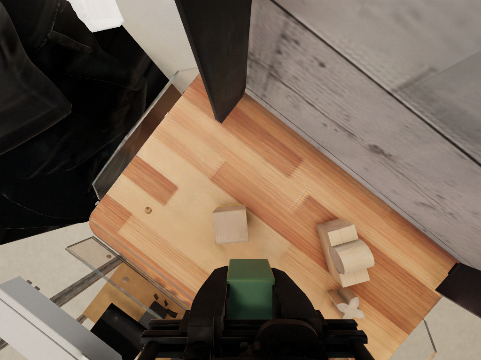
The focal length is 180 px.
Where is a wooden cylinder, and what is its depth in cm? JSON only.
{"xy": [361, 254], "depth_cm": 17.4}
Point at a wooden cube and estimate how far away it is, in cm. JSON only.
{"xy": [225, 230], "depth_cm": 15.8}
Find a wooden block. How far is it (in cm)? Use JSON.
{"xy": [338, 227], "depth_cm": 19.0}
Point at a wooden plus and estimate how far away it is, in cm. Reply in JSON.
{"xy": [347, 300], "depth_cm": 19.8}
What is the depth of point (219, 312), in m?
0.081
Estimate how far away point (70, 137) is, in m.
0.239
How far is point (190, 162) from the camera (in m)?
0.217
